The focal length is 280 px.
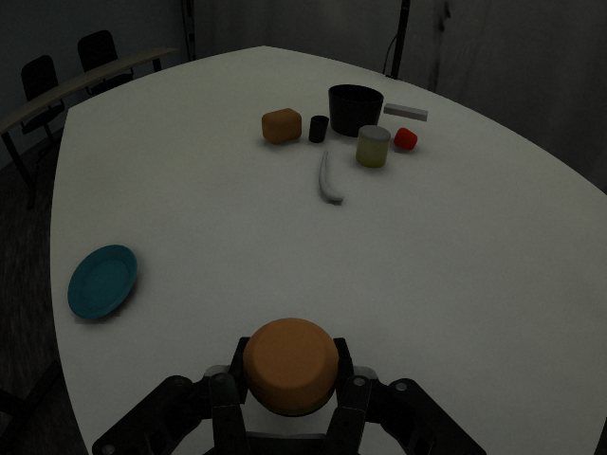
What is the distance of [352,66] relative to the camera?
0.836 meters

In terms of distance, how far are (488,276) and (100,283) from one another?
427mm

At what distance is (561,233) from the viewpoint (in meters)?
0.303

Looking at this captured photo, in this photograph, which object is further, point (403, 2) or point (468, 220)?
point (403, 2)

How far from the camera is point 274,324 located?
13.3 cm

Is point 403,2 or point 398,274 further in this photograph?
point 403,2

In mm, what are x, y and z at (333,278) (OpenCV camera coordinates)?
(29, 48, 266)

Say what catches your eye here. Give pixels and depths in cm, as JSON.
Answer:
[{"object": "toy loaf", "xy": [273, 122], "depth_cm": 40.6}, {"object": "black beaker", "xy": [317, 130], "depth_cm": 42.4}, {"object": "blue dish", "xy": [90, 293], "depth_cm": 24.0}, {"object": "spoon", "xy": [330, 194], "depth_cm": 33.6}, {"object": "black container", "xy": [345, 104], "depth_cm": 41.7}, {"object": "green can", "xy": [375, 150], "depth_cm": 37.1}]

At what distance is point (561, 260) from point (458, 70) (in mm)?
1252

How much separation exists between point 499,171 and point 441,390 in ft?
1.307

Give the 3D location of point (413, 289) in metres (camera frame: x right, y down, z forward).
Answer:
(0.107, 0.060, 0.254)

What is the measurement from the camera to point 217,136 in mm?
471

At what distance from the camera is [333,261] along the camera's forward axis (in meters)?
0.280

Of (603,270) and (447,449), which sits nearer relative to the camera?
(447,449)

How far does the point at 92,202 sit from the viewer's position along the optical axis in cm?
35.0

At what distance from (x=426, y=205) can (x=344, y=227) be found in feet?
0.393

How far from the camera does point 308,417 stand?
176mm

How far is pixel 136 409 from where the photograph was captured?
0.082 m
